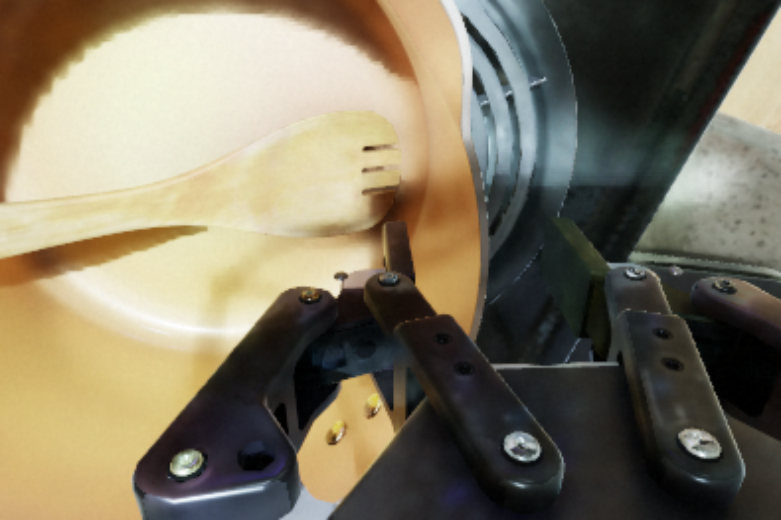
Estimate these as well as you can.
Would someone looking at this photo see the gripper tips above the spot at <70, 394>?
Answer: yes
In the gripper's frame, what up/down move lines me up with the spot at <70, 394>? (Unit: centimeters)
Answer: down: 9.0 cm
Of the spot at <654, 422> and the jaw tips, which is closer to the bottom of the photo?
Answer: the spot at <654, 422>
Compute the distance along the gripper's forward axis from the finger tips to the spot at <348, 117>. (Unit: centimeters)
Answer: 7.5 cm
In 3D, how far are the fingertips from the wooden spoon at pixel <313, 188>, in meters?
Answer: 0.091 m
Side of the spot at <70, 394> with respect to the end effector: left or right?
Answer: left
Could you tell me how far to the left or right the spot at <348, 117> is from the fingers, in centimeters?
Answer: left: 4.2 cm
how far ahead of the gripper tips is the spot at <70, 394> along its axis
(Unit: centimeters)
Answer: 3.2 cm
